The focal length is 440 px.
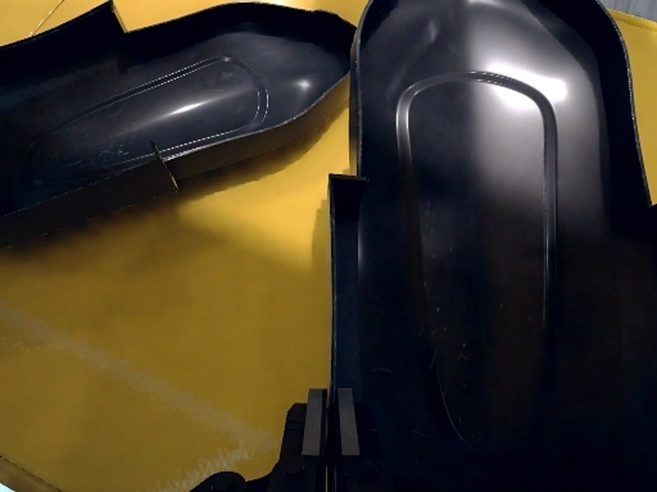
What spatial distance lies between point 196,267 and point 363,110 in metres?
0.156

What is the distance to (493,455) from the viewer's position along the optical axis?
18.6cm

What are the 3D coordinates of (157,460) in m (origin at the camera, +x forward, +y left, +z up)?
(0.256, 0.100, -0.125)

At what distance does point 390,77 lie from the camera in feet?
0.727

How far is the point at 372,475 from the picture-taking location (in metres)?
0.116

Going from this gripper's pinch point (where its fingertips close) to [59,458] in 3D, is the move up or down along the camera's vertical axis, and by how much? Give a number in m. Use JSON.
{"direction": "down", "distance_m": 0.061}

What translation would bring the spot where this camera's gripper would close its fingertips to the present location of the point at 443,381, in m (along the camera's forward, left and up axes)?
(0.032, -0.049, 0.005)

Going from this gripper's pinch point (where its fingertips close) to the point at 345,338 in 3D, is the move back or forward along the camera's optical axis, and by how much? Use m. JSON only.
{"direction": "forward", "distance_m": 0.027}

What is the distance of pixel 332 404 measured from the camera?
5.91 inches

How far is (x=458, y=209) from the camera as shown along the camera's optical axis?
8.22 inches

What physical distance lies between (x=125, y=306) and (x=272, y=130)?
151 mm

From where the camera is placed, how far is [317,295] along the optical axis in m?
0.288

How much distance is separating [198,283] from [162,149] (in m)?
0.103

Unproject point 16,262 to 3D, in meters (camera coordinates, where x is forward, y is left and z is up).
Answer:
(0.300, 0.212, -0.011)

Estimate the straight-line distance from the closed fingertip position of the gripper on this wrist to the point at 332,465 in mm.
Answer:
15

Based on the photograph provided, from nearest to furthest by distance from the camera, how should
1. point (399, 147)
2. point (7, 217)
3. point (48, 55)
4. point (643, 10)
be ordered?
1. point (399, 147)
2. point (7, 217)
3. point (48, 55)
4. point (643, 10)

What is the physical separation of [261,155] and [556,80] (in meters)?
0.195

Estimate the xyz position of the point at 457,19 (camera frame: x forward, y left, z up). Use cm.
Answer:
(23.6, -6.9, 12.1)

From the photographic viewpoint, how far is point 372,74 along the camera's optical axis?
0.720 ft

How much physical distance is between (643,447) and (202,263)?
0.831 feet

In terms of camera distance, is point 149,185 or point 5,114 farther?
point 5,114

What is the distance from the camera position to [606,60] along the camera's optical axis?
0.213 m

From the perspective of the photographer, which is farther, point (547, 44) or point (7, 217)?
point (7, 217)

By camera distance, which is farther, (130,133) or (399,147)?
(130,133)

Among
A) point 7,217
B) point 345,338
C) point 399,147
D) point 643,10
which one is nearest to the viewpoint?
point 345,338

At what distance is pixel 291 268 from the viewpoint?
0.295 metres

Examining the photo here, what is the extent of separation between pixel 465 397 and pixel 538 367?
35mm
